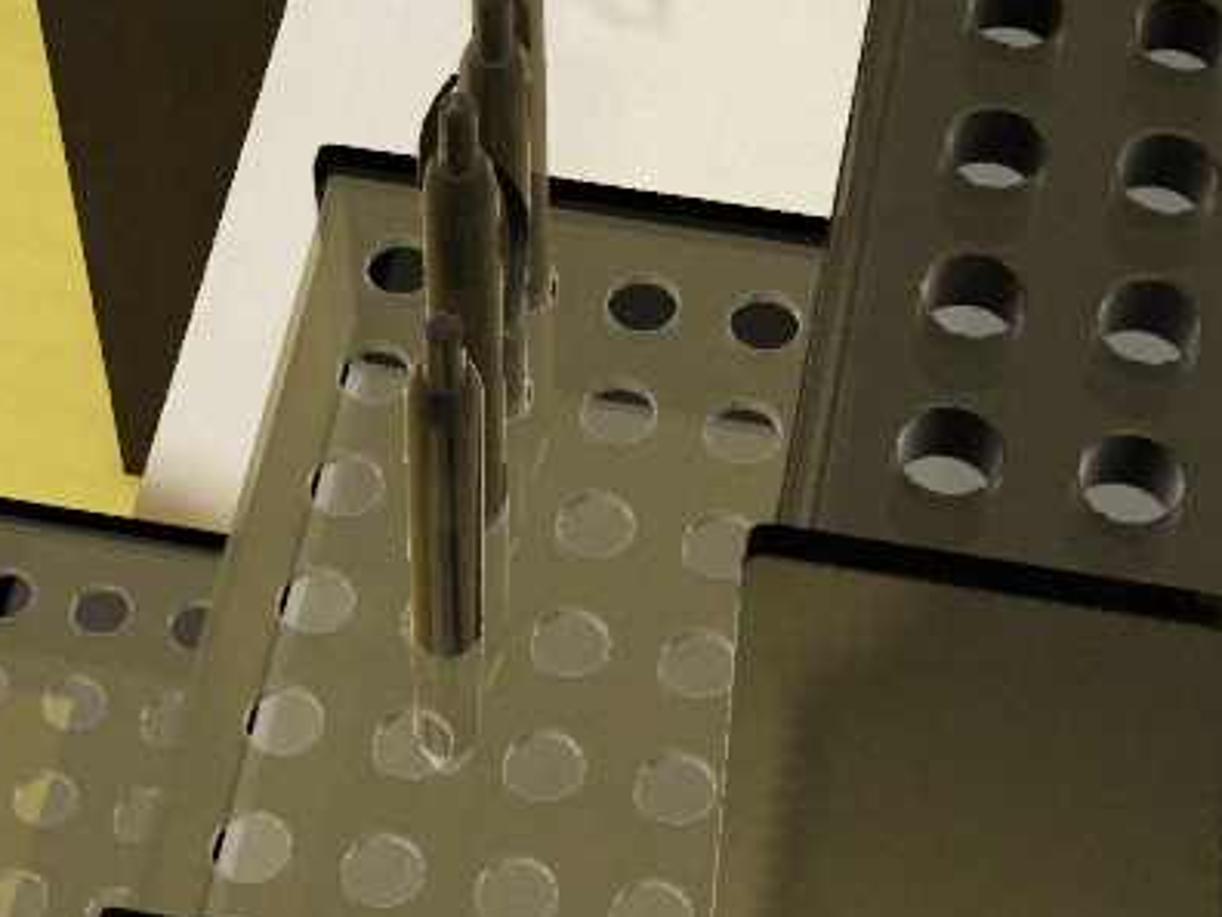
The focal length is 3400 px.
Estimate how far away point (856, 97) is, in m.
0.39
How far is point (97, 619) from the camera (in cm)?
69.0
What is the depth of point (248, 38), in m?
1.52
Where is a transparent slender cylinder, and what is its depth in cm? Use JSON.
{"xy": [439, 588], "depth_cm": 47.6}
